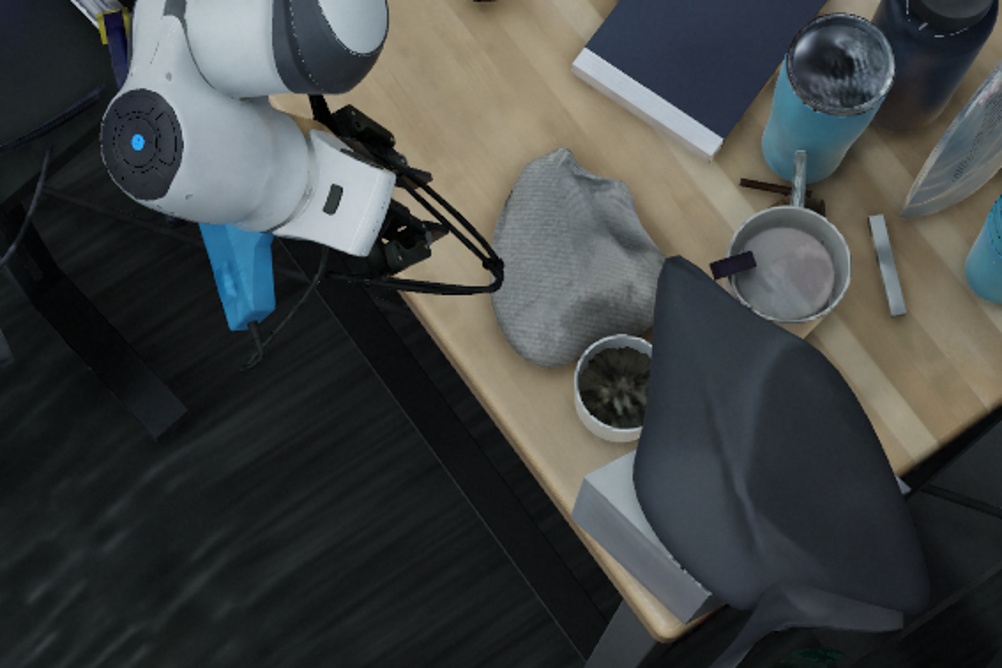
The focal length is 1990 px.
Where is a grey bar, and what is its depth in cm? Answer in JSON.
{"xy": [896, 296], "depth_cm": 171.3}
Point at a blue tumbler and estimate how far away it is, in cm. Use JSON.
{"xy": [842, 80], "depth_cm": 158.6}
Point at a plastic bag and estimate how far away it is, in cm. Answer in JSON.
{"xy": [967, 140], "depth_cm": 157.4}
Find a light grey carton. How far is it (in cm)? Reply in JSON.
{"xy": [626, 534], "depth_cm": 156.2}
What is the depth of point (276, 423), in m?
2.736
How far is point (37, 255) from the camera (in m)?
2.569
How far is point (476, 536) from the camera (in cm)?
270.1
